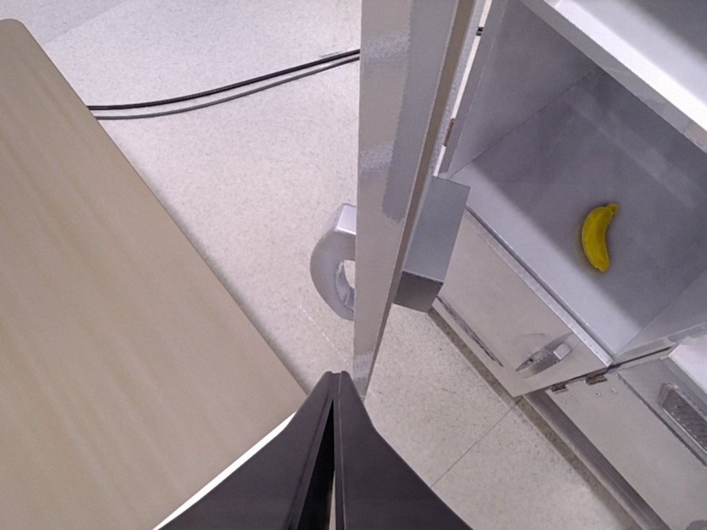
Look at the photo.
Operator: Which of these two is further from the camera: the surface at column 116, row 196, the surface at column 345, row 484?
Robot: surface at column 116, row 196
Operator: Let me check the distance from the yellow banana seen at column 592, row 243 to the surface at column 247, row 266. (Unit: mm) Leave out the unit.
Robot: 586
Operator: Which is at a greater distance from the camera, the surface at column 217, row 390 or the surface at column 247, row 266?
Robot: surface at column 247, row 266
